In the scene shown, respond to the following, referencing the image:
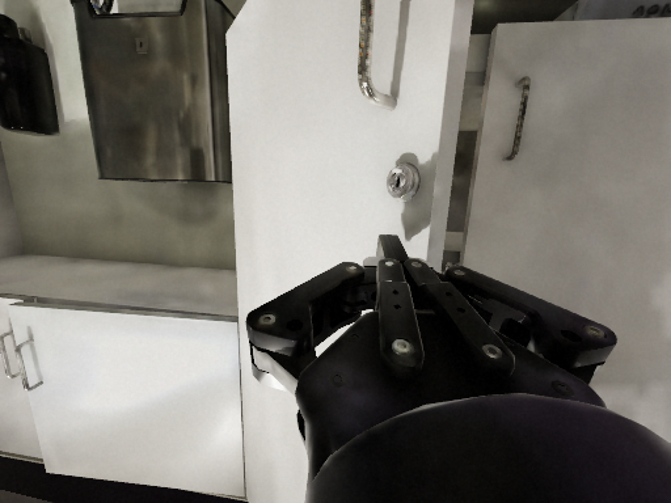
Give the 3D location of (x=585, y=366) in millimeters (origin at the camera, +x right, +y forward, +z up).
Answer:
(82, 87, -38)

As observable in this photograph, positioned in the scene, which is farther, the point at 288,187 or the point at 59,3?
the point at 59,3

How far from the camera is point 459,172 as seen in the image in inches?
27.14

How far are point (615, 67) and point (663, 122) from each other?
0.101m

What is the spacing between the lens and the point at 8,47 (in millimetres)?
691

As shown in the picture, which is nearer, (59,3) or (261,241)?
(261,241)

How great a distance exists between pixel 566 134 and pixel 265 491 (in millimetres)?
764

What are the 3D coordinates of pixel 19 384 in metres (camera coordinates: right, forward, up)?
(-0.747, 0.630, -0.314)

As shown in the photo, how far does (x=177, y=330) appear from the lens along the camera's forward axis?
1.738 feet

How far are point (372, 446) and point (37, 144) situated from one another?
1.308 meters

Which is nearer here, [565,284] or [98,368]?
[565,284]

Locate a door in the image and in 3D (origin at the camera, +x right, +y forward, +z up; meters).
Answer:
(129,419), at (-0.454, 0.586, -0.370)

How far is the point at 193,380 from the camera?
551 mm

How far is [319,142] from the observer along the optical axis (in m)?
0.244

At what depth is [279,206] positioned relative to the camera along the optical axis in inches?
12.70

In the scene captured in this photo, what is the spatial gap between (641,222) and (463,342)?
52.1cm

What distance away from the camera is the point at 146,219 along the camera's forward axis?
0.856 metres

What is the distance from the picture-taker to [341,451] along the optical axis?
0.048m
